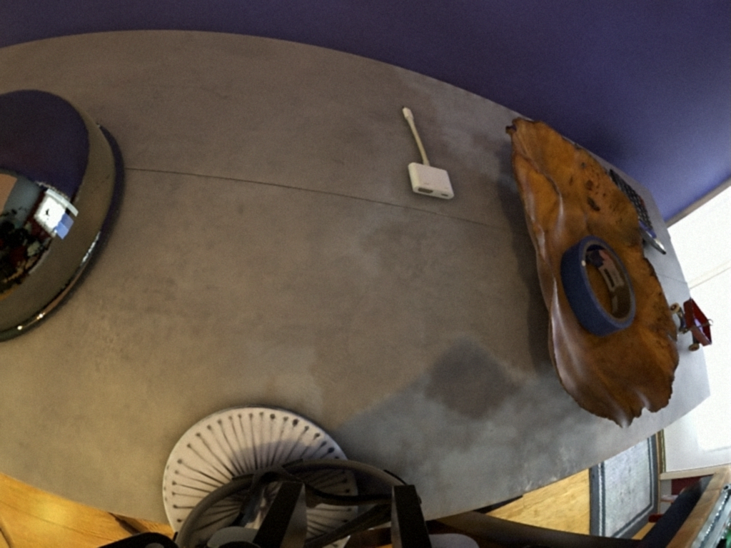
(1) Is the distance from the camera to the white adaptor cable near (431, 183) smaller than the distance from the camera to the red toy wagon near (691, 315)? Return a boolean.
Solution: True
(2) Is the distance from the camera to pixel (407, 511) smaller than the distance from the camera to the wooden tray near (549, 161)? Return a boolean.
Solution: True
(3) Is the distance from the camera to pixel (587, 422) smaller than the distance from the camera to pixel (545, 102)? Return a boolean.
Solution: True
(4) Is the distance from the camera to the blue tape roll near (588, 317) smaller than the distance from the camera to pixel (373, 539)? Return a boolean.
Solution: True
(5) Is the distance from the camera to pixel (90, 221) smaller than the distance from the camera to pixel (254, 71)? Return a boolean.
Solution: True
